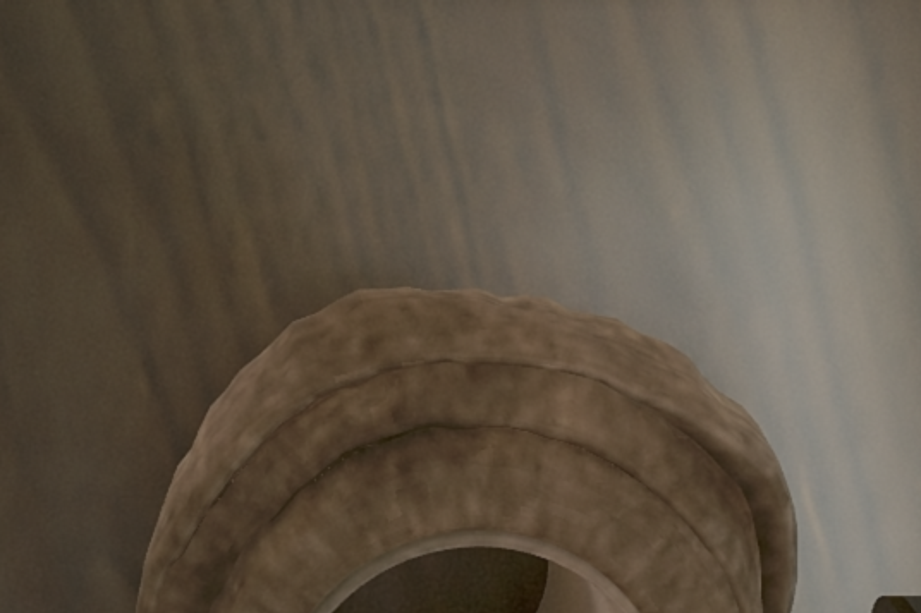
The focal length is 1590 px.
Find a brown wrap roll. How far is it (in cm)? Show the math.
Location: (292, 512)
Endpoints: (159, 514), (795, 514)
Size in pixels = 795 − 159 = 636 px
Real size ≈ 5.5 cm
Depth = focal length × real size / size in pixels = 1590 × 5.5 / 636 = 13.8 cm
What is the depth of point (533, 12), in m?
0.21
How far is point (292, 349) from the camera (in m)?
0.15
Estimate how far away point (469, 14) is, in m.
0.20
